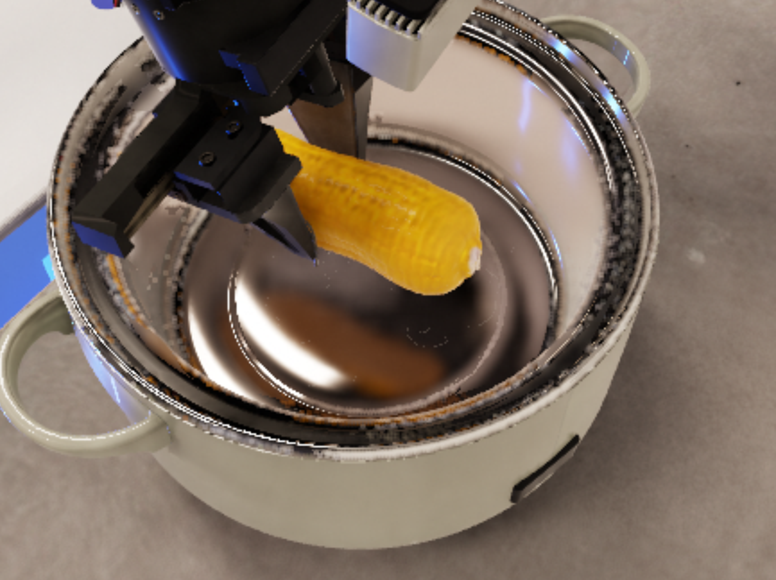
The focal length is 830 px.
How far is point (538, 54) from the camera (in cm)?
37.9
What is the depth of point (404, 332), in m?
0.393
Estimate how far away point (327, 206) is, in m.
0.312
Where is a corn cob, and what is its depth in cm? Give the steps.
Position in the image: (328, 187)
Opposite edges: (348, 257), (392, 166)
Span in the image = √((392 − 348)² + (257 − 166)²) = 101 px
True span ≈ 4.0 cm
Distance = focal length × true span / span in the image = 830 × 4.0 / 101 = 32.9 cm
